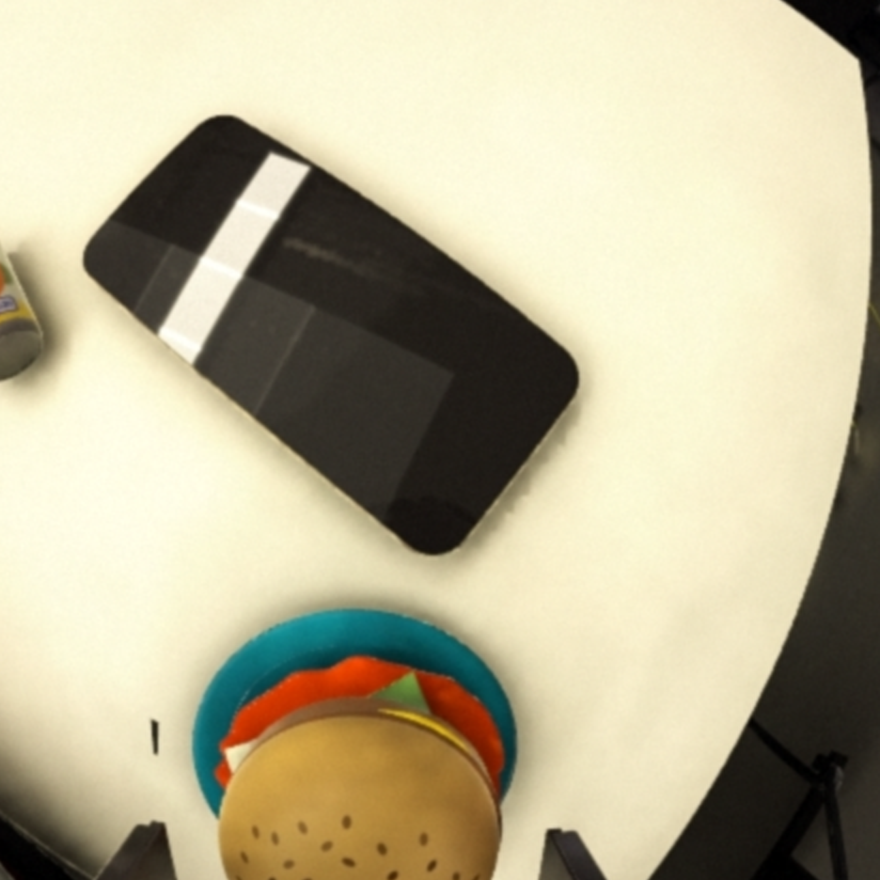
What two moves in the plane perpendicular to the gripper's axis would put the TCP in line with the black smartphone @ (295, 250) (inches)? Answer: You'd move 0.7 inches left and 6.1 inches up.
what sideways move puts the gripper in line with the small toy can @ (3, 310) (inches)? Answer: Roughly 4.4 inches left.
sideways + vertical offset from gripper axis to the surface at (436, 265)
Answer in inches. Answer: It's 0.8 inches right and 5.9 inches up.
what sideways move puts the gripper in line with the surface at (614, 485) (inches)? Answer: Roughly 3.1 inches right.
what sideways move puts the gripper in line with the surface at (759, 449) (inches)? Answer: Roughly 5.5 inches right.
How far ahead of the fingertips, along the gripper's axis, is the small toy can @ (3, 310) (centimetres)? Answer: 1.7 centimetres in the pointing direction.
